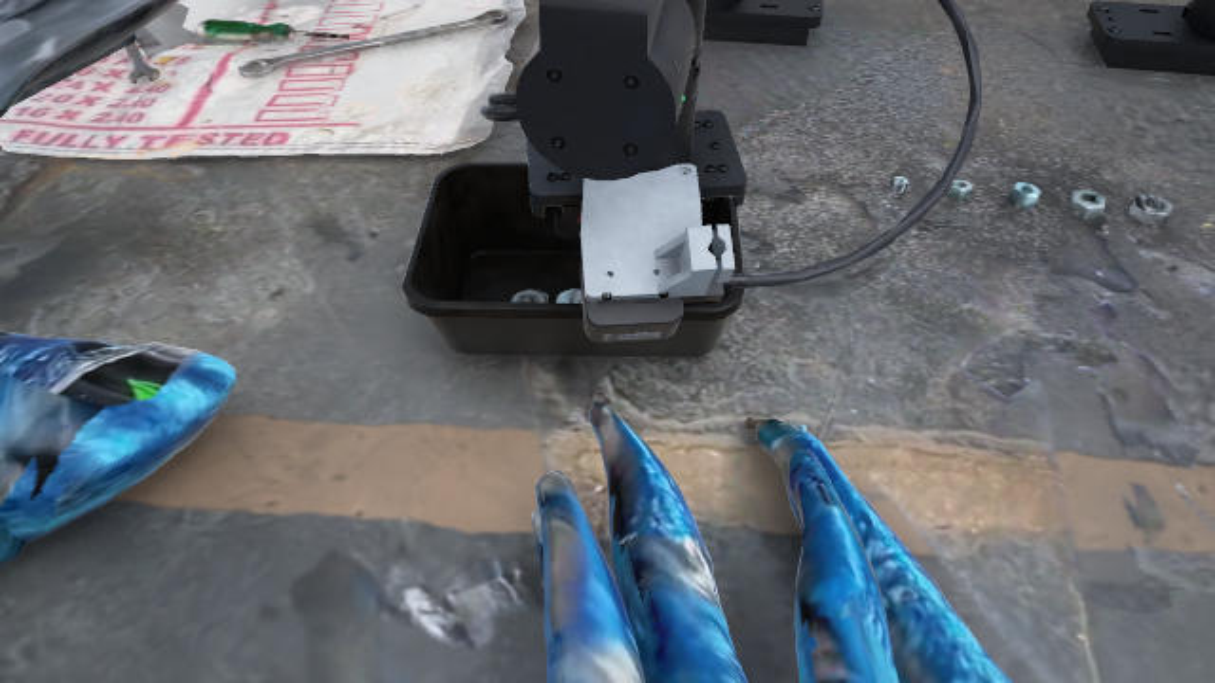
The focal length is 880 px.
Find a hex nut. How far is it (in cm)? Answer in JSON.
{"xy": [1149, 203], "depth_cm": 57.6}
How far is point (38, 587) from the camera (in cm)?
39.5
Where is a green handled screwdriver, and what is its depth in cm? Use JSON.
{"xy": [228, 33], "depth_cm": 75.6}
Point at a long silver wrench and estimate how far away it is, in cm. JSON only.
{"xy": [488, 18], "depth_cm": 76.1}
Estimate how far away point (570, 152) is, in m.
0.316
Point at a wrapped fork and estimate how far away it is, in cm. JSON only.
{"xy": [840, 613], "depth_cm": 31.8}
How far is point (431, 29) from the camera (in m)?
0.751
